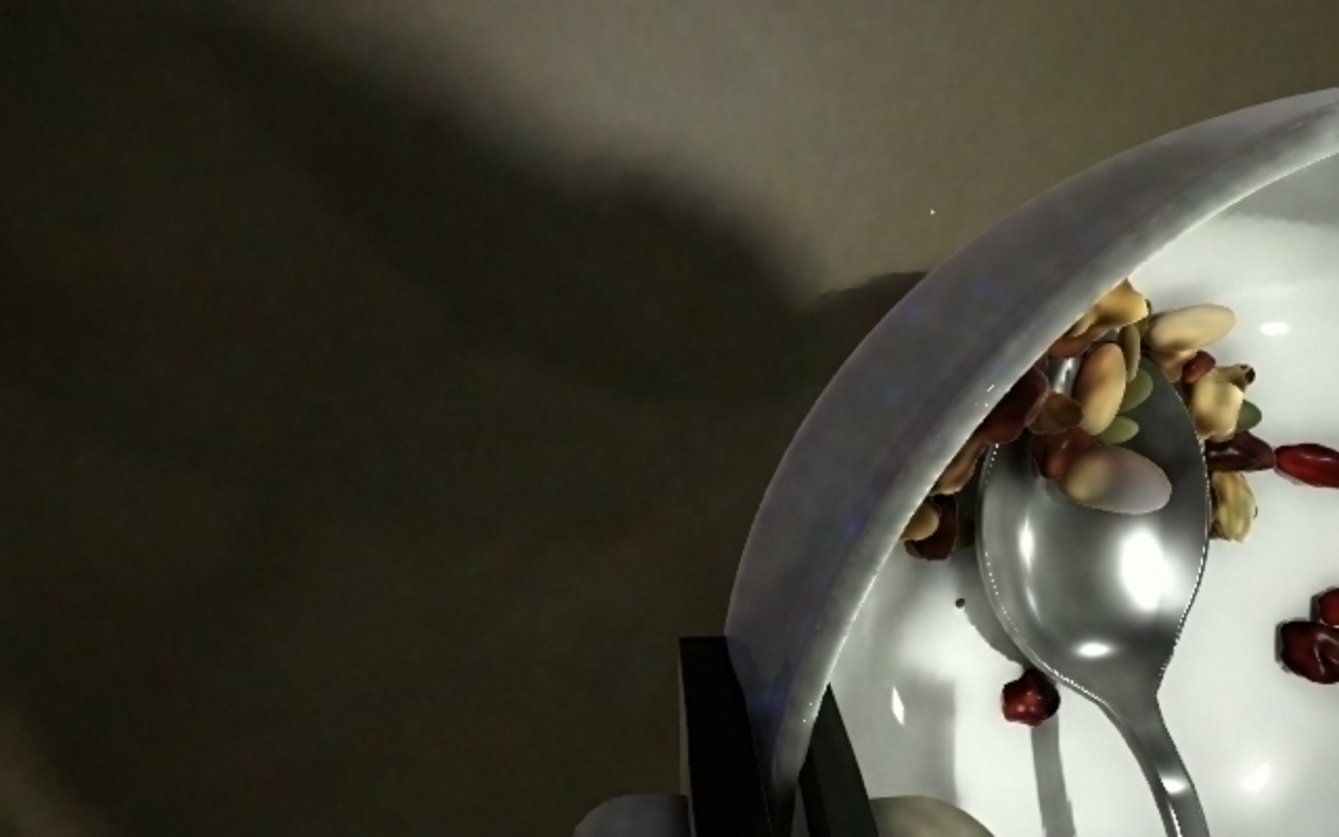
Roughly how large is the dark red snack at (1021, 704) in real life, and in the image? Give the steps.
True size ~ 1.2 cm
Opposite edges: (1004, 717), (1052, 684)
Size in the image = sqrt((1052 - 1004)**2 + (717 - 684)**2) = 58 px
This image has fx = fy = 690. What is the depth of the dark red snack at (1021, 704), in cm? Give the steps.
Depth = focal length * true size / size in the image = 690 * 1.2 / 58 = 14.3 cm
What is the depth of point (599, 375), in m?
0.187
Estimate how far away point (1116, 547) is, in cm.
13.0
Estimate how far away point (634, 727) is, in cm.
21.3
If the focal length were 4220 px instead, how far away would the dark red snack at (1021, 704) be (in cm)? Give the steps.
Depth = focal length * true size / size in the image = 4220 * 1.2 / 58 = 87.3 cm
